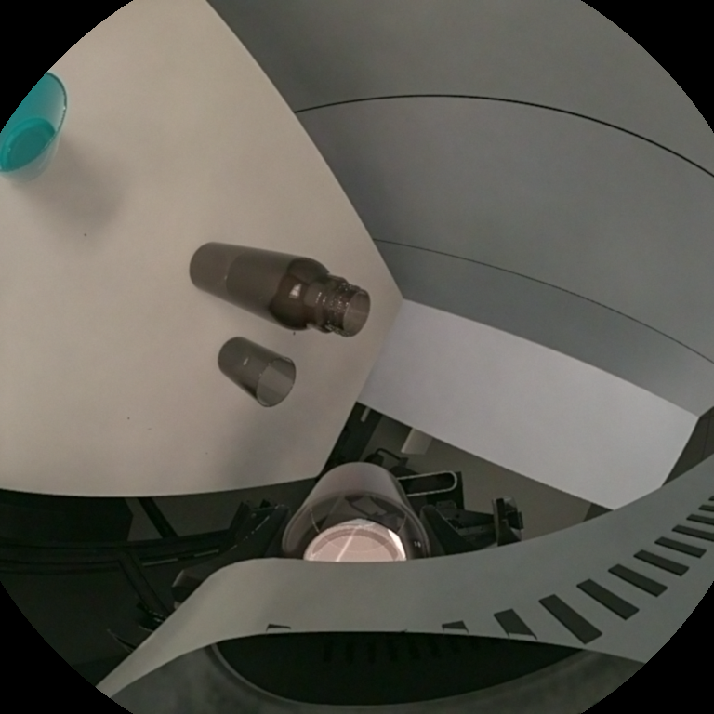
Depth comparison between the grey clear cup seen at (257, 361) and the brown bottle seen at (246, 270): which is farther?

the grey clear cup

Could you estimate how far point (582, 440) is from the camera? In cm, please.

68.1 cm

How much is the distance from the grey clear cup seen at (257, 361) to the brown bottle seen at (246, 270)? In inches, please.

5.3 in

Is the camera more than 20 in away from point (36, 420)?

no

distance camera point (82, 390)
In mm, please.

218 mm

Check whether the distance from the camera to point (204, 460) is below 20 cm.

no

